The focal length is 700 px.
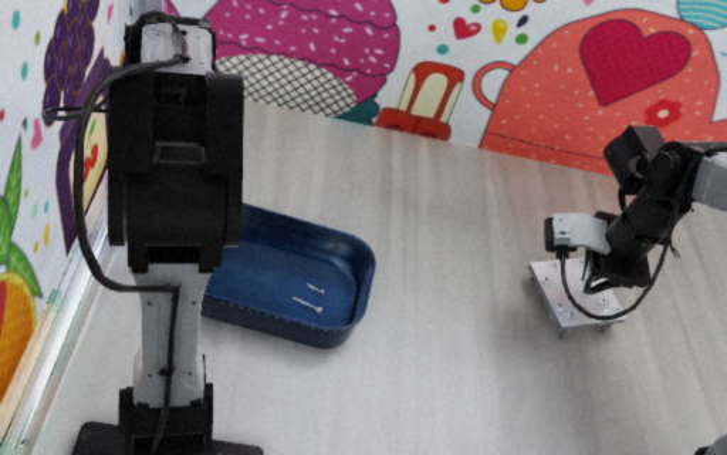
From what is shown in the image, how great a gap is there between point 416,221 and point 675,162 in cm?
43.0

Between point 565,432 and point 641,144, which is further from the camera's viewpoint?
point 565,432

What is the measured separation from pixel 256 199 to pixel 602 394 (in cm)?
56.8

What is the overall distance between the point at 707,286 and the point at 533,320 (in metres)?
0.344

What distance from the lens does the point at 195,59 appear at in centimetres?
55.6

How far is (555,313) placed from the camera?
98.8cm

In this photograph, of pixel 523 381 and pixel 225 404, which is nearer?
pixel 225 404

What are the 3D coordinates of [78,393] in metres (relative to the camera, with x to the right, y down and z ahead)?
(-0.327, 0.190, 0.805)

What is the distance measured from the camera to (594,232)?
35.21 inches

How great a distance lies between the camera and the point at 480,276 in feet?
3.462

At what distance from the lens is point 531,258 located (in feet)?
3.621

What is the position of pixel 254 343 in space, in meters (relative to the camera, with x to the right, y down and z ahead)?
(-0.139, 0.148, 0.897)

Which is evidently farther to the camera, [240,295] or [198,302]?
[240,295]

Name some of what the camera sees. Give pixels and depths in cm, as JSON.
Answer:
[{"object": "blue tray", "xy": [239, 289], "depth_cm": 94.2}]

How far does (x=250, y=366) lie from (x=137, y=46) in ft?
1.339

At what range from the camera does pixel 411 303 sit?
3.259 ft

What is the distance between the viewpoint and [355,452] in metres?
0.831

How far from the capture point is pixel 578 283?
1.035 meters
